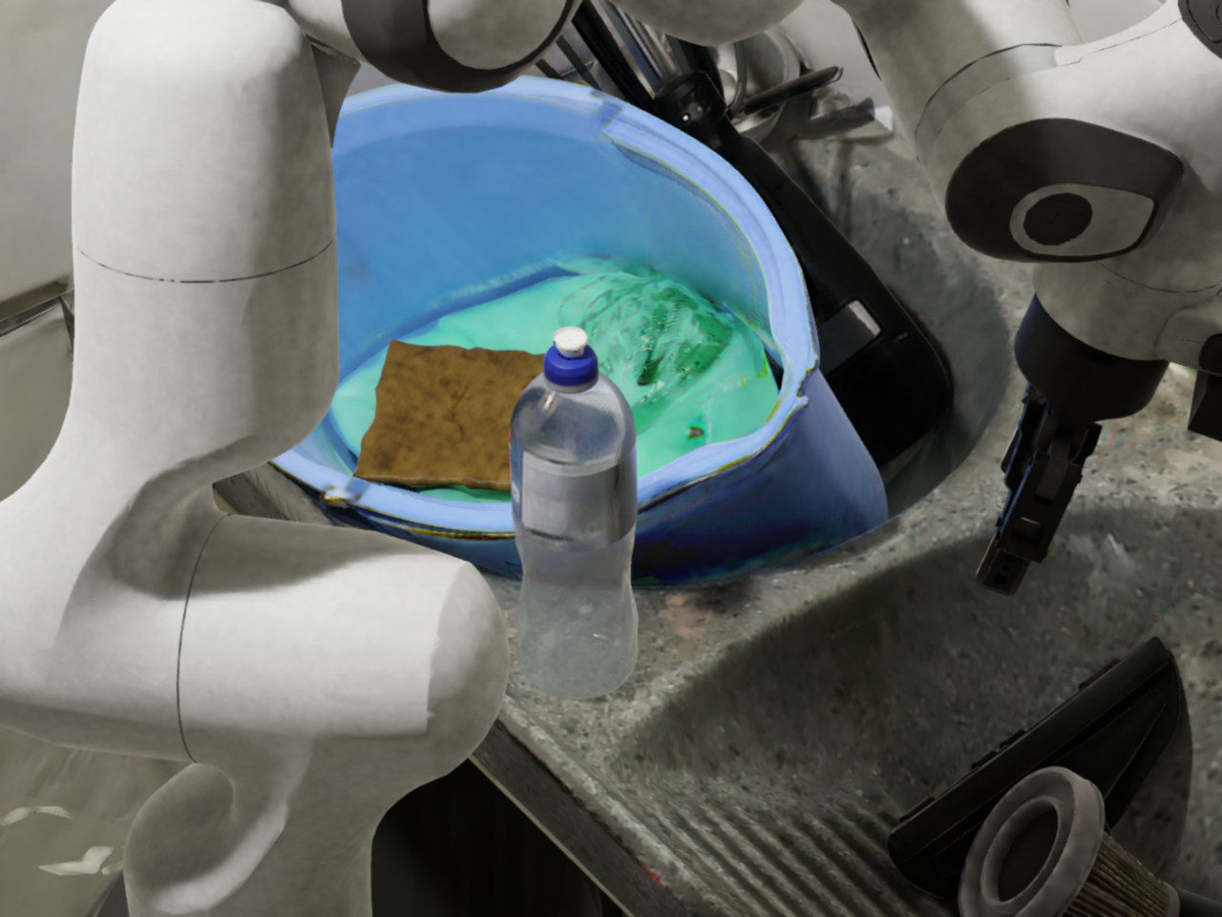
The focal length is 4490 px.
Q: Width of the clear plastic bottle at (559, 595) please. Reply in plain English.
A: About 0.06 m.
